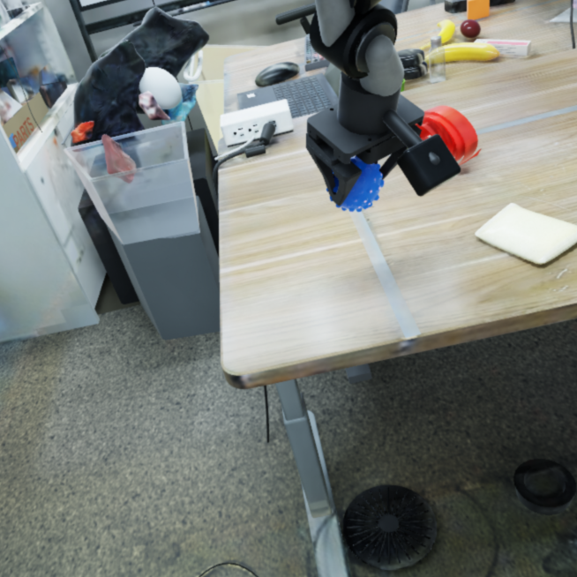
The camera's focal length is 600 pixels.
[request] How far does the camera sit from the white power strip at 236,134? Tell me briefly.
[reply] 119.9 centimetres, roughly.
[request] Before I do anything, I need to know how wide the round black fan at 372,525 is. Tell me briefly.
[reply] Roughly 21.6 centimetres.
